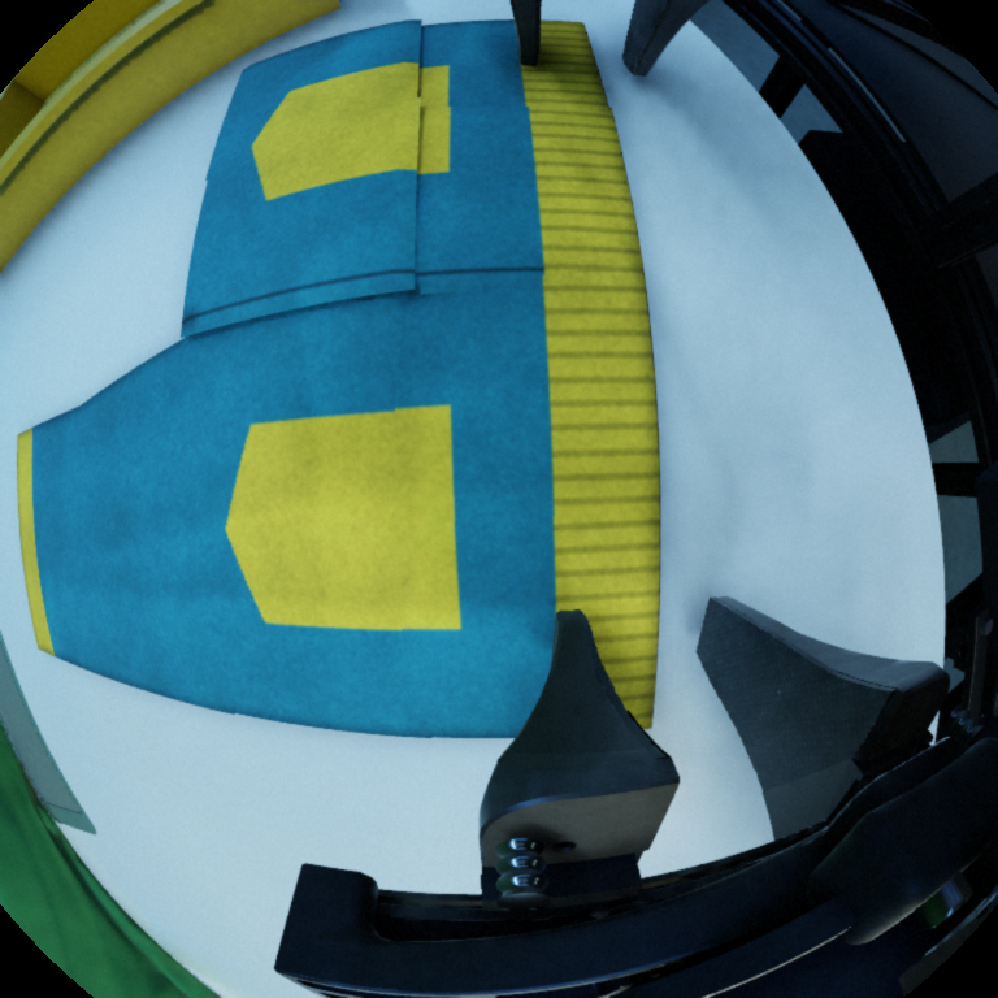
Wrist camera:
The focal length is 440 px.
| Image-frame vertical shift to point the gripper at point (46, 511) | up |
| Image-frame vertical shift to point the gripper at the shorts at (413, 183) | up |
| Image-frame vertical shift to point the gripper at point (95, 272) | up |
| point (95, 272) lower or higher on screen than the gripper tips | higher |
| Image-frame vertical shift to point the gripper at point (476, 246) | up |
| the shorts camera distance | 0.115 meters |
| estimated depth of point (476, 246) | 0.118 meters |
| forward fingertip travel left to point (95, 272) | 0.071 meters |
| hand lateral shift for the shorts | 0.068 meters left |
